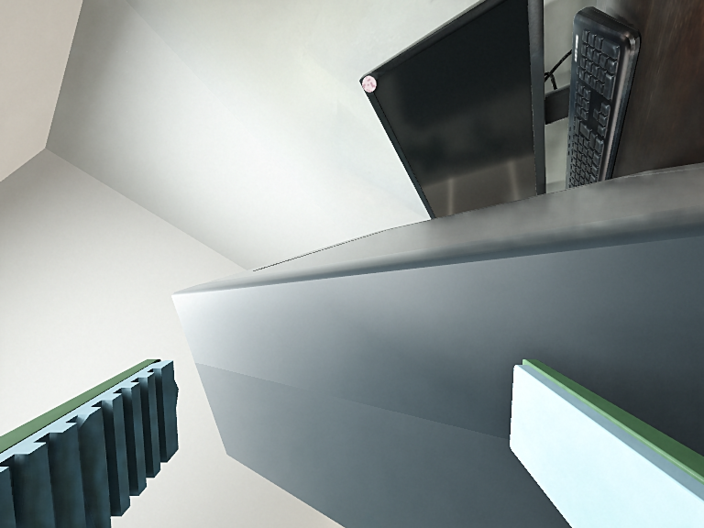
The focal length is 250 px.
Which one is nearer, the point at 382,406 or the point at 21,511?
the point at 21,511

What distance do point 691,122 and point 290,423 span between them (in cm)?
45.5

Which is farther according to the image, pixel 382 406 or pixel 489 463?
pixel 382 406

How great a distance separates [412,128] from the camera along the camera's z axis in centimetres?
58.0

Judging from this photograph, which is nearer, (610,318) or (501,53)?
(610,318)

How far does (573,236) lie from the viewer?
7.0 cm

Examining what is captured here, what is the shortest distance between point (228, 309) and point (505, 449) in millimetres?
168

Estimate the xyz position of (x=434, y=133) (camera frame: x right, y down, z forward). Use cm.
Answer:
(19.5, -30.7, 57.8)

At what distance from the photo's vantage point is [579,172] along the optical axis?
0.532 m

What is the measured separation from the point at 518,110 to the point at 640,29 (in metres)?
0.200

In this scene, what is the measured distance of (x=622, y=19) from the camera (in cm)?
34.0

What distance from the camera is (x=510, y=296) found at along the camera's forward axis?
0.076 metres

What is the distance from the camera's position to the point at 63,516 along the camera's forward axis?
0.039m

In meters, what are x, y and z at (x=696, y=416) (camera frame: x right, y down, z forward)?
(0.085, 0.038, 0.061)

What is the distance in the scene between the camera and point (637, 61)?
32.0cm

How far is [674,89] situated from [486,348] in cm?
40.3

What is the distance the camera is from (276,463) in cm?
19.0

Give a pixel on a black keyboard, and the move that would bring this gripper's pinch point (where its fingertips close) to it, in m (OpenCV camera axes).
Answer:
(592, 77), offset (0.386, -0.334, 0.329)
